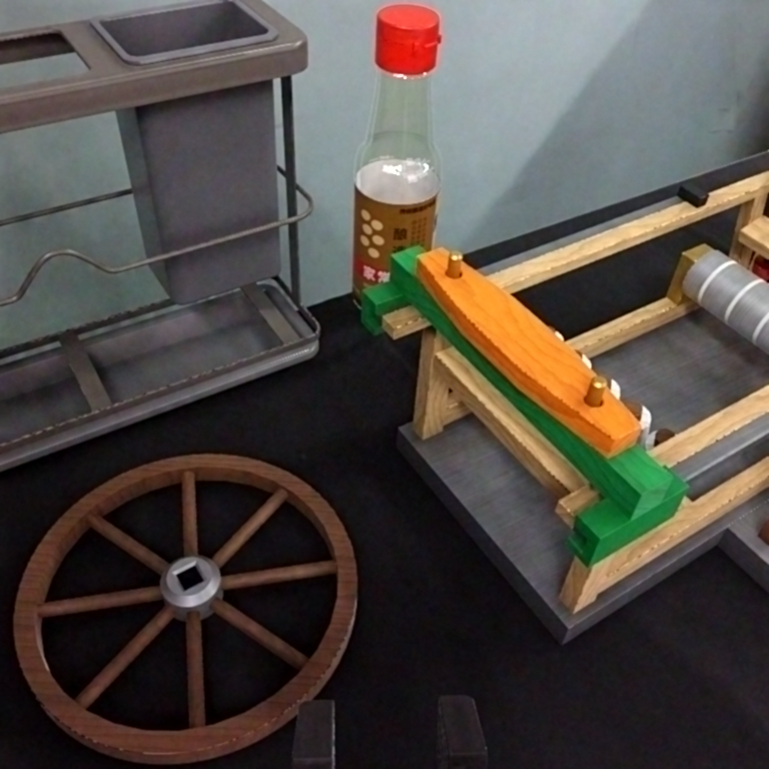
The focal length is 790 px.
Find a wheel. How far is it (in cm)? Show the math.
Location: (191, 604)
Edges: (30, 687), (345, 529)
Size in pixels = sqrt((345 - 30)^2 + (687 - 529)^2) = 352 px
True size: about 13.4 cm
Distance from the camera = focal length * true size / size in pixels = 790 * 13.4 / 352 = 30.1 cm
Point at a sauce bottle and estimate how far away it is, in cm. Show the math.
Location: (402, 125)
Edges: (355, 156), (441, 157)
Size in pixels = sqrt((441 - 355)^2 + (157 - 156)^2) = 86 px
True size: about 4.5 cm
Distance from the camera = focal length * true size / size in pixels = 790 * 4.5 / 86 = 41.3 cm
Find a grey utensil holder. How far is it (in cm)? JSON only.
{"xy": [113, 79], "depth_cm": 28.8}
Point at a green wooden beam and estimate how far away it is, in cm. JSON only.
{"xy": [643, 486], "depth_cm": 24.0}
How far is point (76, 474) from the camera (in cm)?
37.7
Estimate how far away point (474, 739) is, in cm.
15.8
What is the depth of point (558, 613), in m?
0.32
